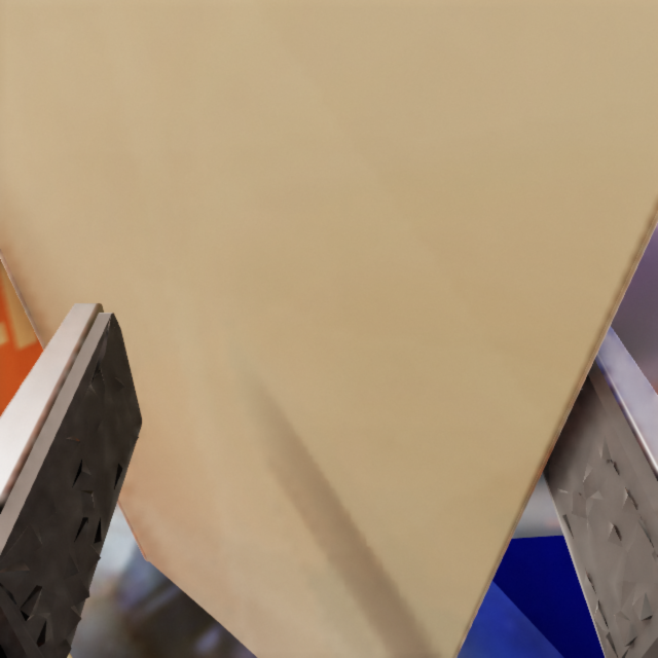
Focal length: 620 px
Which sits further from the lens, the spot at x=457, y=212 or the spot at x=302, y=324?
the spot at x=302, y=324

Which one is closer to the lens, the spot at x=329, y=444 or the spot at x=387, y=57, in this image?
the spot at x=387, y=57

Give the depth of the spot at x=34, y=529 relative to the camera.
around 67 mm

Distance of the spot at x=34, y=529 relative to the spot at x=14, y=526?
around 3 mm

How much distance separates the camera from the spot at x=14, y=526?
around 64 mm

